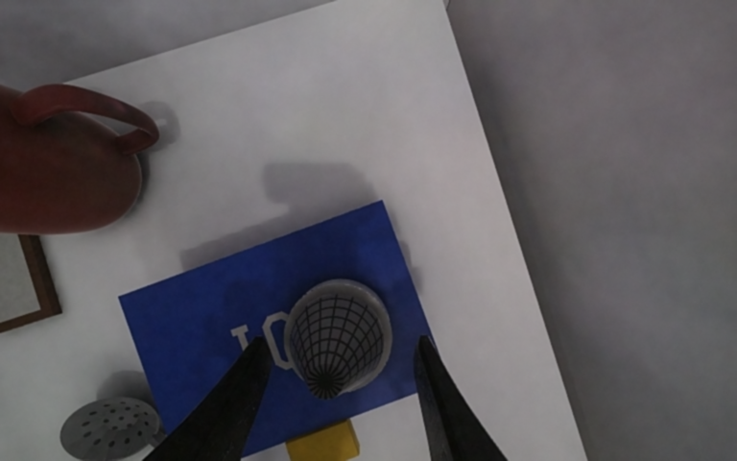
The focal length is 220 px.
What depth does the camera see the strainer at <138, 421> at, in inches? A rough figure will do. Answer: Somewhere near 7 inches.
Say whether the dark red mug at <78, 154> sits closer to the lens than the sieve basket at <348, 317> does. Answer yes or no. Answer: No
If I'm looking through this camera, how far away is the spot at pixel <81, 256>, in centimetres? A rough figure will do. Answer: Roughly 19 centimetres.
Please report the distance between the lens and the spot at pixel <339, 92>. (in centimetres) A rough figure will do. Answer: Somewhere near 19 centimetres.
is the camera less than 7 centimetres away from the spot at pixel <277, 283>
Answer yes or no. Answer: No
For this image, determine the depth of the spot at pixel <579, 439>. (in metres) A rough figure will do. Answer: Depth: 0.19 metres.
